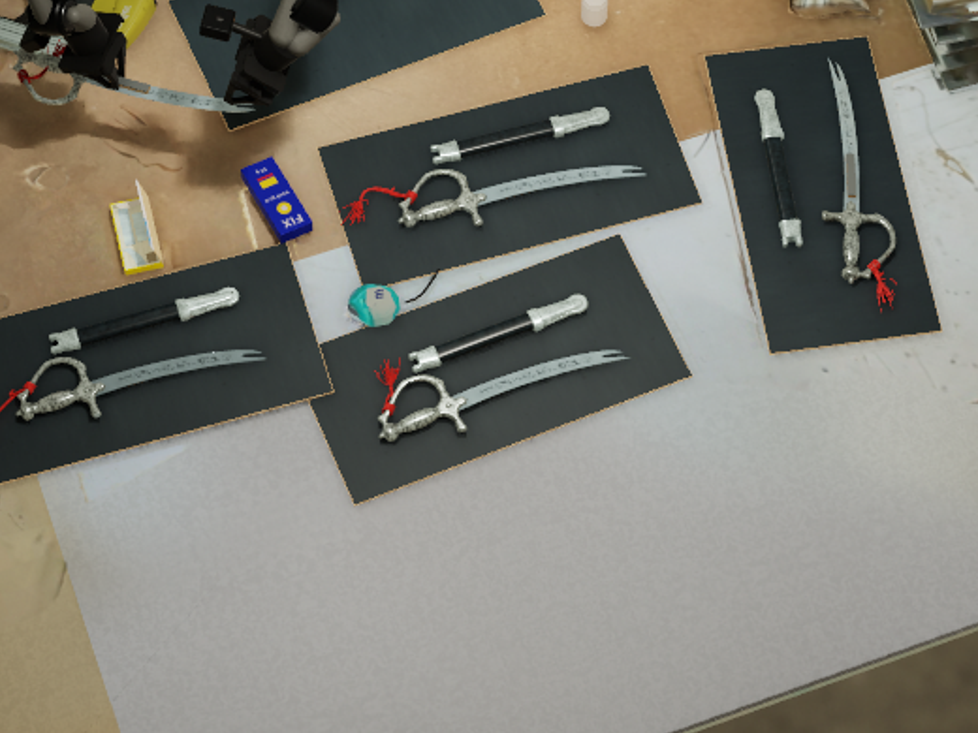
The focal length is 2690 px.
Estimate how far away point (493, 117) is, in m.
4.046
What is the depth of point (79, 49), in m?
3.778
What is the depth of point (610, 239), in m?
3.960
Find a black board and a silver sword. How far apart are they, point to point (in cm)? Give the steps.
Black board: pixel (529, 344), depth ≈ 387.5 cm
Silver sword: pixel (170, 94), depth ≈ 387.4 cm
Offset in the image plane ≈ 63.1 cm
Depth offset = 387.5 - 387.4 = 0.1 cm
Total distance = sqrt(offset in the image plane^2 + depth offset^2) = sqrt(63.1^2 + 0.1^2) = 63.1 cm
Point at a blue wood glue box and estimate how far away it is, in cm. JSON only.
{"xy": [281, 207], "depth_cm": 393.2}
